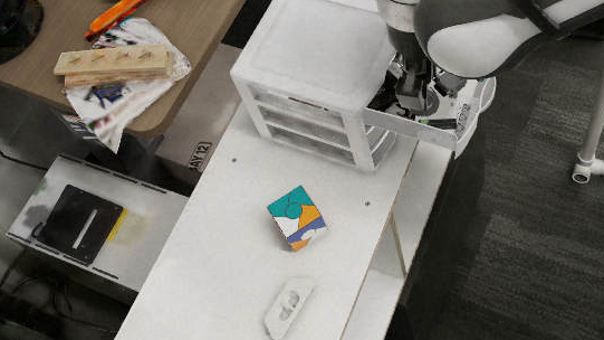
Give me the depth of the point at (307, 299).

I'd say 0.96 m.

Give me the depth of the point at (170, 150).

I'd say 1.86 m.

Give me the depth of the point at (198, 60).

I'd say 1.29 m.

